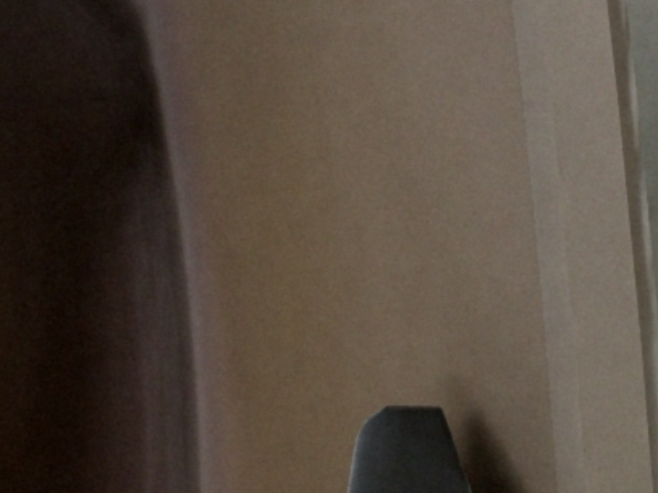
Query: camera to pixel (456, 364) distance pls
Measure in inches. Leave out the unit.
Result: 3.7
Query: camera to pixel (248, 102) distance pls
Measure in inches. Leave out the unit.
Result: 6.5
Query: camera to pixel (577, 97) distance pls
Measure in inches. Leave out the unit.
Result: 3.0
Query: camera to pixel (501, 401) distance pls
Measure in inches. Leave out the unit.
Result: 3.4
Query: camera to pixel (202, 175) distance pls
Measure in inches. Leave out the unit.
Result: 8.3
